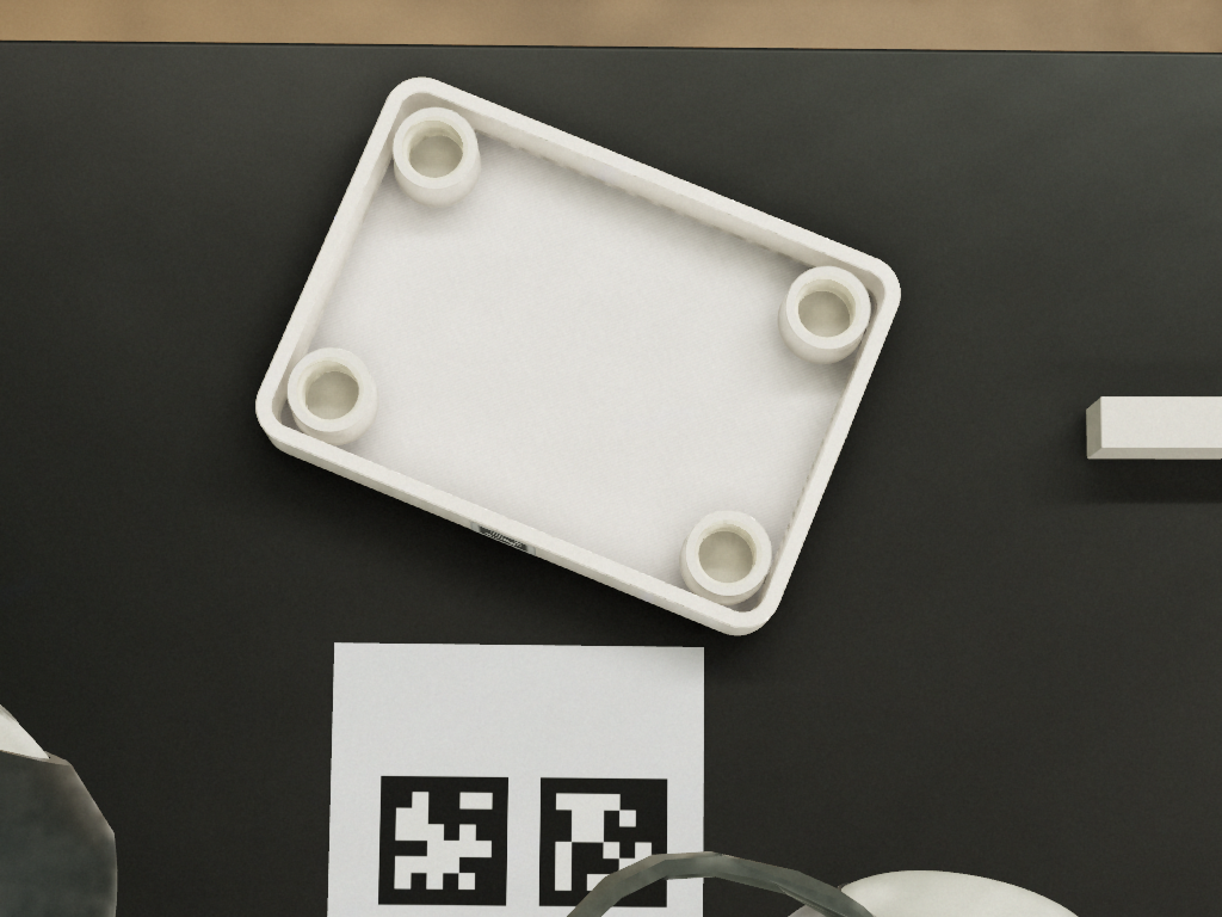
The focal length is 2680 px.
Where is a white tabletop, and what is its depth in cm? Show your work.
Location: (633, 426)
Edges: (321, 249), (837, 460)
Size in pixels = sqrt((837 - 321)**2 + (460 - 249)**2) = 557 px
Actual size ~ 21.1 cm
Depth = focal length * actual size / size in pixels = 2680 * 21.1 / 557 = 101.5 cm
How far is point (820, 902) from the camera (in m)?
0.565
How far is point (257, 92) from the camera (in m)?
1.053
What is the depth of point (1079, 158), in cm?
105.7
